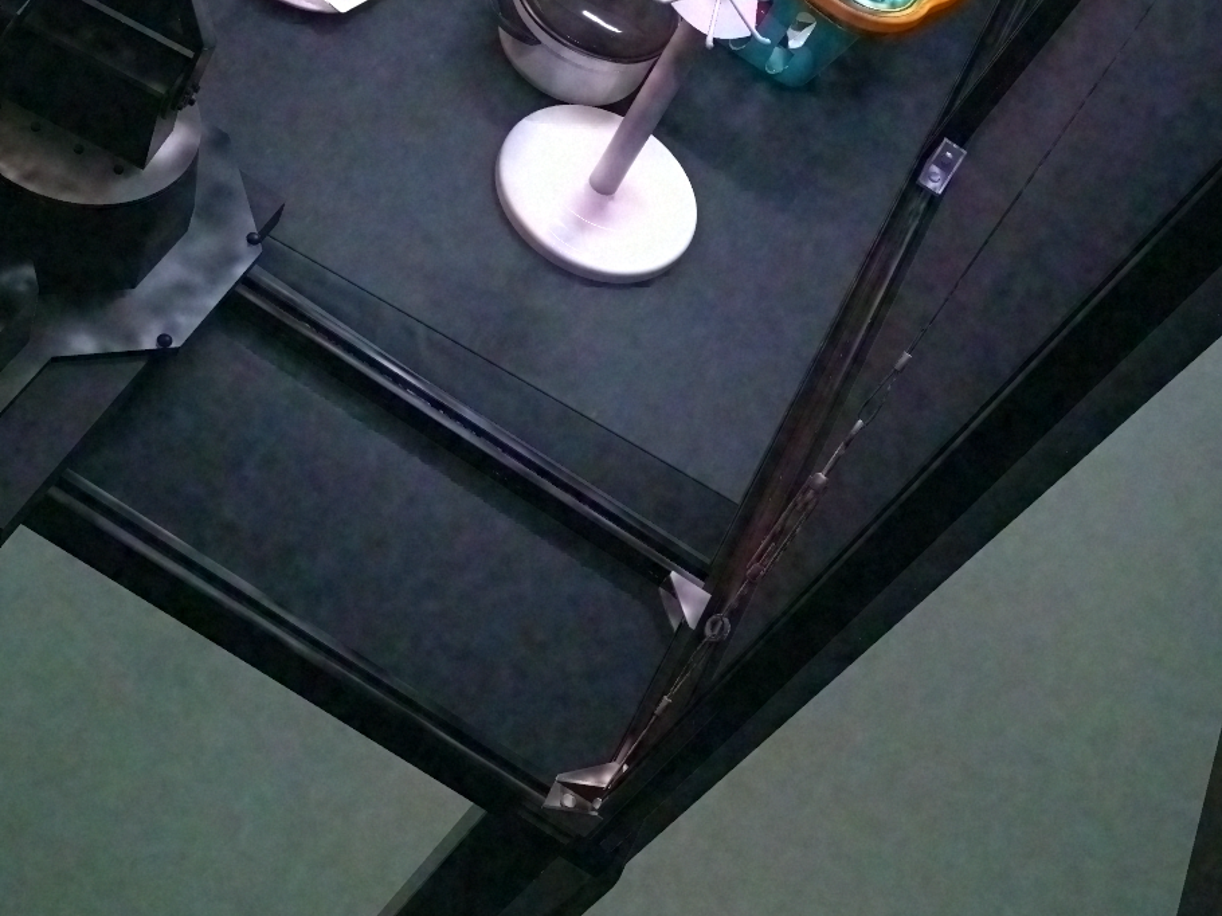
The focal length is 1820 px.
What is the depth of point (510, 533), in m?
1.053
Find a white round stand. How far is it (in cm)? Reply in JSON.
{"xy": [634, 211], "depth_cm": 120.2}
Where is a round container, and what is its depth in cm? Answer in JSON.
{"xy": [572, 78], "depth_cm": 122.1}
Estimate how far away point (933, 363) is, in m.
0.950
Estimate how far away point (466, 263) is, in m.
1.143
